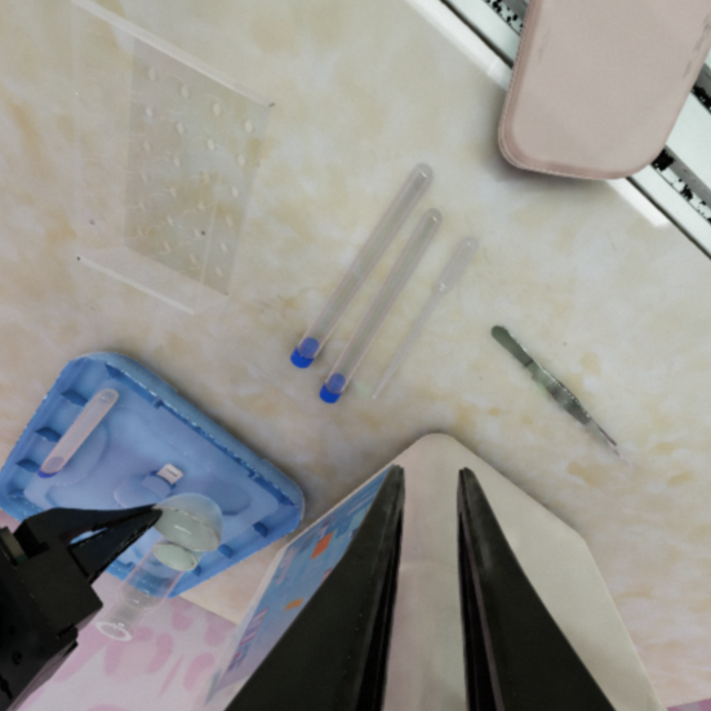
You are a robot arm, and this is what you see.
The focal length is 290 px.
3D dist the spot at (267, 89) to the white porcelain dish @ (190, 512) - 0.31 meters
the test tube @ (396, 287) distance from lens - 0.18 meters
the white porcelain dish @ (190, 512) camera distance - 0.29 meters
distant one of the spot at (429, 658), the plastic dropper @ (450, 279) - The plastic dropper @ (450, 279)
the spot at (267, 89) vs the spot at (489, 552) depth delta - 0.09 meters
z offset the spot at (218, 678) from the clear plastic rack @ (158, 75) - 0.15 meters
